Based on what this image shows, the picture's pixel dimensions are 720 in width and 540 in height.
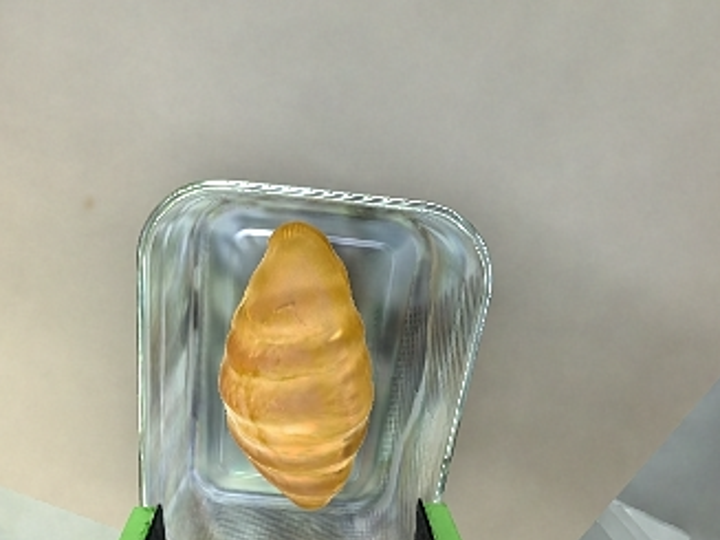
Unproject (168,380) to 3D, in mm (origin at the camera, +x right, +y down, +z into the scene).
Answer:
(-84, 48, 200)

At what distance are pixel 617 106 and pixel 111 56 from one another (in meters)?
0.214

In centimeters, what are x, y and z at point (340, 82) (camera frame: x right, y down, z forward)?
(-1.0, -7.7, 21.3)

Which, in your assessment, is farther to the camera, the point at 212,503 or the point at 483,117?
the point at 212,503

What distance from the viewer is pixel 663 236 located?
0.804 ft

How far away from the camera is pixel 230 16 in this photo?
0.203 metres

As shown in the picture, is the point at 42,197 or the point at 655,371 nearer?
the point at 42,197

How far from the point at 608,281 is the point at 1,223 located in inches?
11.33

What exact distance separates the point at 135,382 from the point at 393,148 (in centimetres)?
17.1

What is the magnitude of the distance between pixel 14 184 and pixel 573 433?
0.999 feet

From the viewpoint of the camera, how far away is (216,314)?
0.756ft

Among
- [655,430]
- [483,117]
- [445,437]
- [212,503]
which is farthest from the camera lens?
[655,430]

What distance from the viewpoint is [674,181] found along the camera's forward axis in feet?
0.784

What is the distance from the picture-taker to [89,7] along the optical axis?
0.196 metres

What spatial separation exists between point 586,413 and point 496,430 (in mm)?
48

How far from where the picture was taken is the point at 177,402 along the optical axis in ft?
0.708

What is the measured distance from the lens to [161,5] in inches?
7.84

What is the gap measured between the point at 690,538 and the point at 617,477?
1453 millimetres

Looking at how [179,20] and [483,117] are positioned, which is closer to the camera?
[179,20]

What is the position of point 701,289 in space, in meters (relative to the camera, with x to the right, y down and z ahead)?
(0.163, 0.011, 0.254)

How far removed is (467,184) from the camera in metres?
0.229

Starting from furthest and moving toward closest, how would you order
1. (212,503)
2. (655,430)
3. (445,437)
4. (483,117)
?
1. (655,430)
2. (212,503)
3. (483,117)
4. (445,437)

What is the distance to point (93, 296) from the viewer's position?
0.223 m
